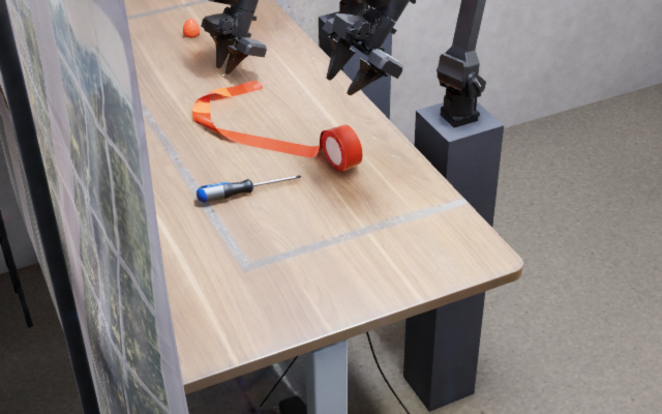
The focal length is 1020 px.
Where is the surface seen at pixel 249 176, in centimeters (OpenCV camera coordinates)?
(-16.5, -6.2, 207.3)

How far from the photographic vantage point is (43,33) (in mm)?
1567

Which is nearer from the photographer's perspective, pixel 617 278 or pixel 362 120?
pixel 362 120

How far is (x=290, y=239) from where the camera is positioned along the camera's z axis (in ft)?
6.280

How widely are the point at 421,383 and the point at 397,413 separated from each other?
0.102m

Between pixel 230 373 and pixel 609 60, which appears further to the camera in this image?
pixel 609 60

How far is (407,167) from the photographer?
209.2cm

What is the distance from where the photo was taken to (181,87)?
234.9 centimetres

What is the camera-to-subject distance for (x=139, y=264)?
135.1 cm

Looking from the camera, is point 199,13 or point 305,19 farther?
point 305,19

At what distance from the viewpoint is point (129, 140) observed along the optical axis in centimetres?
121.8

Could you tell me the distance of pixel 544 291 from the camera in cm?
306.4

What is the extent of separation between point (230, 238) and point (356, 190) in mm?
281

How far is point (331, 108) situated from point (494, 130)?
36.4 cm

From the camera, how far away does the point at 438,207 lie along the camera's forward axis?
1986mm

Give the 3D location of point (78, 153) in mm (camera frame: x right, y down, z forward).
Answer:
(-387, -82, 1561)

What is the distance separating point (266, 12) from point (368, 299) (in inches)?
43.45
